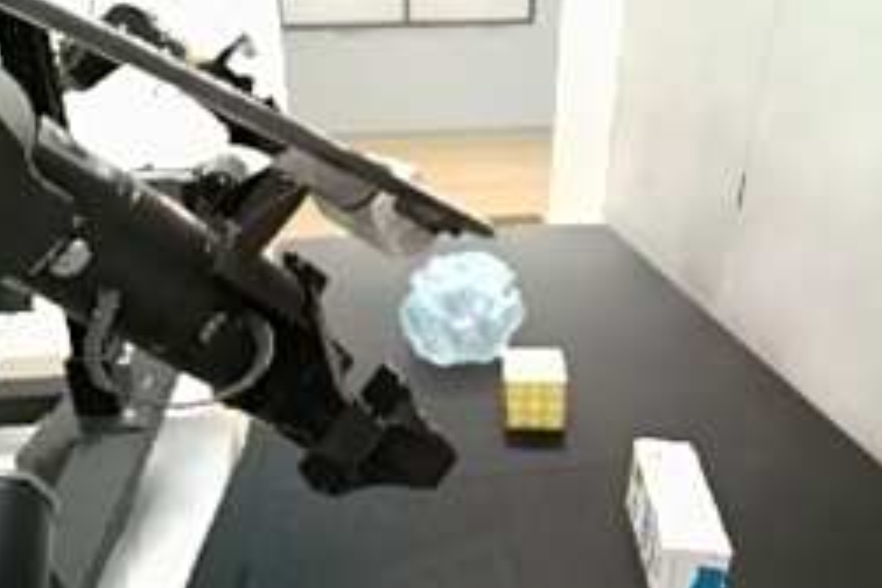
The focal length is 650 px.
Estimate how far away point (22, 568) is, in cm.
26.9
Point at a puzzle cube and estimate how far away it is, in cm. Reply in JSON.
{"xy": [533, 400], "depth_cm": 62.3}
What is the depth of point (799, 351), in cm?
69.1
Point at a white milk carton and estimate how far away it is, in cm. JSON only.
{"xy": [677, 526], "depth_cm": 43.4}
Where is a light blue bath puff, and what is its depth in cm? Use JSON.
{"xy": [481, 323], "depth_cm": 70.2}
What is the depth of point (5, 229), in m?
0.205
